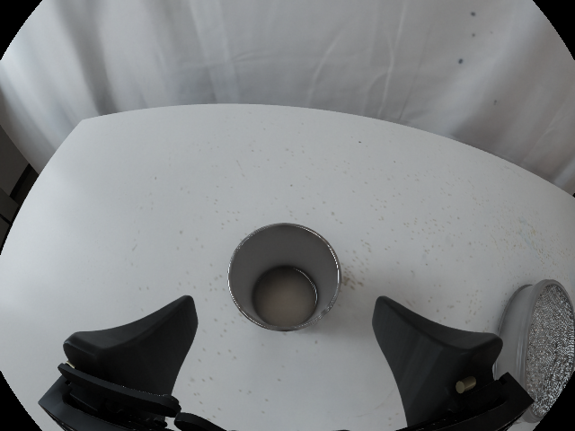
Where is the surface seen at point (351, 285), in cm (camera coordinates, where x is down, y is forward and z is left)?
(6.8, 20.5, -6.2)

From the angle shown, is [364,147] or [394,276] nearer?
[394,276]

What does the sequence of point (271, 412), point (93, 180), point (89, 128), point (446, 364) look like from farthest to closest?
1. point (89, 128)
2. point (93, 180)
3. point (271, 412)
4. point (446, 364)

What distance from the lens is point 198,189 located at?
26.4 cm

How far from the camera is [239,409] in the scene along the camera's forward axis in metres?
0.14

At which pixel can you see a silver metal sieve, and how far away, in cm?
(524, 303), 14.6 cm

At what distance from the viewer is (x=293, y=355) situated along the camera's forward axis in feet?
0.56

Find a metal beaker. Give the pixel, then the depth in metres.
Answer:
[282, 263], 0.209 metres

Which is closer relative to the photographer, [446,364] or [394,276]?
[446,364]

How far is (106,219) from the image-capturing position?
0.24 meters

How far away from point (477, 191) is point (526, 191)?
0.639 feet

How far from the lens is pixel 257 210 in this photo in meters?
0.25

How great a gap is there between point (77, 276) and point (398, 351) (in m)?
0.35

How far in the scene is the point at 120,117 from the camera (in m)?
0.38

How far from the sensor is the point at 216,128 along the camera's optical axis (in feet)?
1.07

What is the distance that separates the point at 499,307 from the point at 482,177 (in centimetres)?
22.6

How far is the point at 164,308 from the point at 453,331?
0.12 metres

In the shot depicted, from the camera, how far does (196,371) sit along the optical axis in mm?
160

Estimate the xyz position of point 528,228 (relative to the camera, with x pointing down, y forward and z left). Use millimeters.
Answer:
(23, 234, -430)
